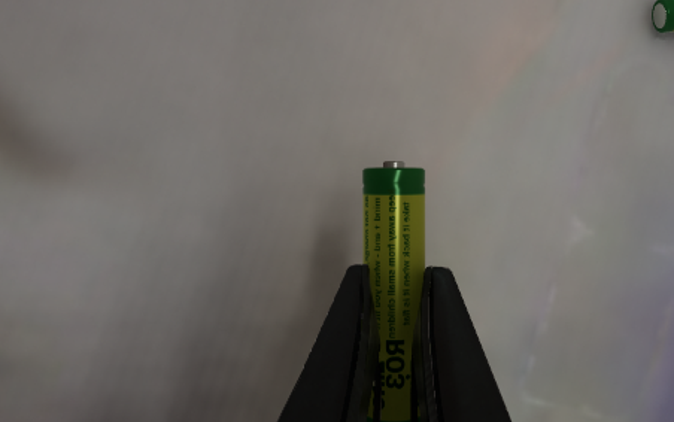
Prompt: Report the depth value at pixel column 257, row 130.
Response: Somewhere near 0.190 m.

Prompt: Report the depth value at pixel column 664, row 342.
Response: Somewhere near 0.192 m.

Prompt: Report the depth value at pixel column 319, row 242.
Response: Somewhere near 0.191 m.

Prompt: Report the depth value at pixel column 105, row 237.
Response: Somewhere near 0.190 m.

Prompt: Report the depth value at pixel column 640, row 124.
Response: Somewhere near 0.190 m.

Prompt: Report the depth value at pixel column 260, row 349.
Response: Somewhere near 0.191 m.

